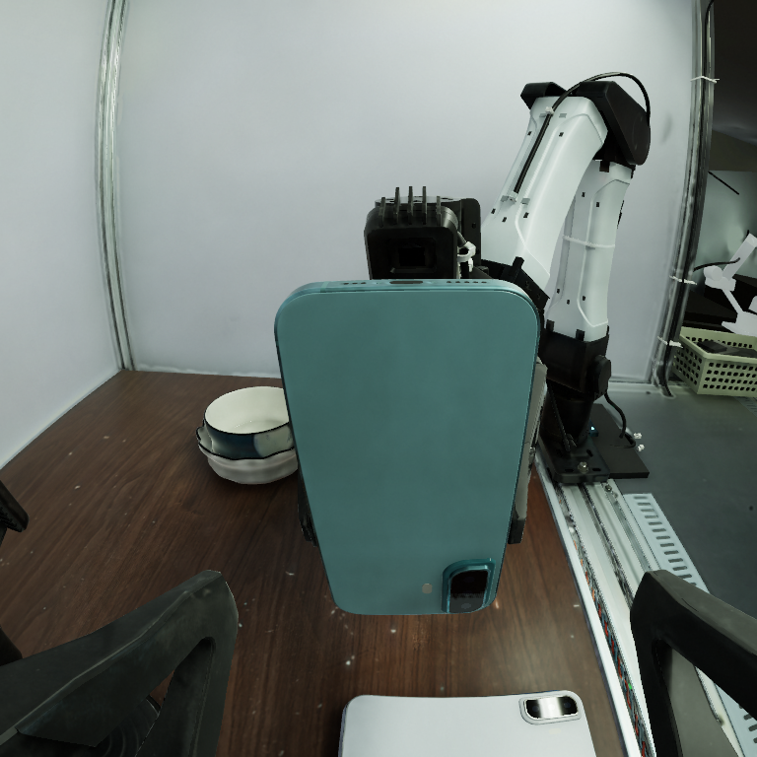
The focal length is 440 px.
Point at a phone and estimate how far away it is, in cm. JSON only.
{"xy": [384, 481], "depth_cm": 13.7}
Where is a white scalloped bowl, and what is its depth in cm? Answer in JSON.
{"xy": [242, 474], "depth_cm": 42.6}
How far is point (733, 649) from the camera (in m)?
0.047
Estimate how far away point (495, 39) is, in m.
0.533
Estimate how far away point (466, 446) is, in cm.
13.1
